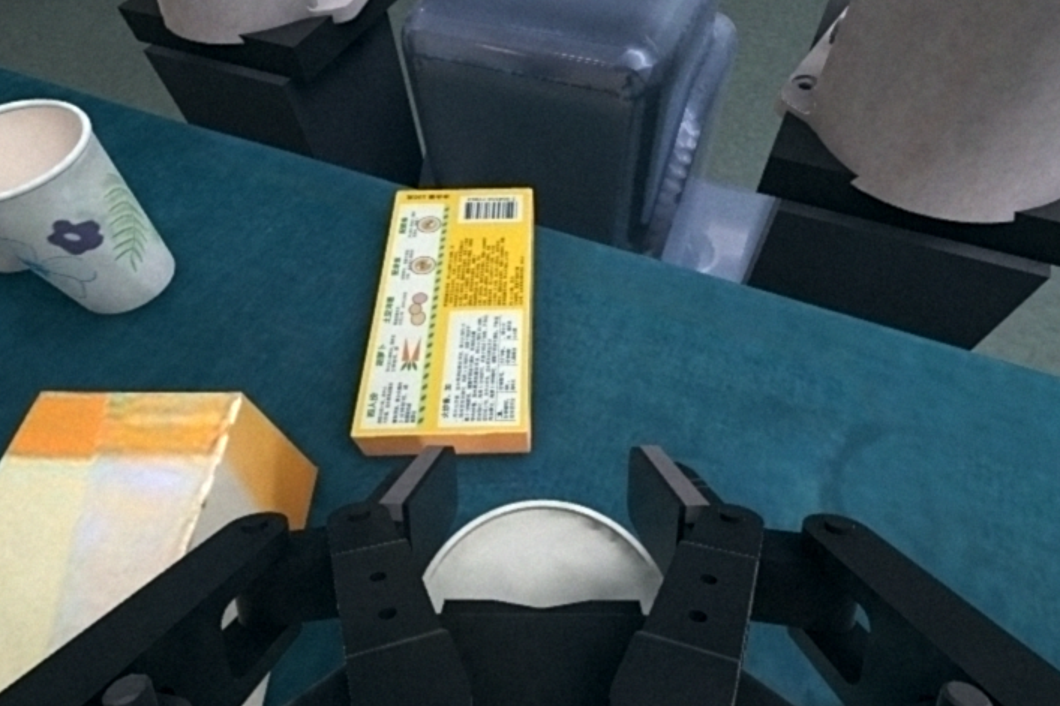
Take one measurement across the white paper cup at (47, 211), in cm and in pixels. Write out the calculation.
Real span ~ 6.8 cm
Edge pixels: (16, 258), (97, 138)
Apparent span = sqrt((97 - 16)**2 + (258 - 138)**2) = 145 px
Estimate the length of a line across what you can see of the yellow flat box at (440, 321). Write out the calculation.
Real span ~ 7.6 cm
Edge pixels: (373, 320), (532, 323)
Apparent span = sqrt((532 - 373)**2 + (323 - 320)**2) = 159 px
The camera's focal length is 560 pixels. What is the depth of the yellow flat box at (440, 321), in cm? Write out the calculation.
Distance = focal length * real span / apparent span = 560 * 7.6 / 159 = 26.8 cm
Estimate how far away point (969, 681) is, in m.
0.070
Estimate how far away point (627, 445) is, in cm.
25.0
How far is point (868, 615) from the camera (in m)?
0.088
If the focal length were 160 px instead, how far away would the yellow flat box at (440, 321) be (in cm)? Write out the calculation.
Distance = focal length * real span / apparent span = 160 * 7.6 / 159 = 7.6 cm
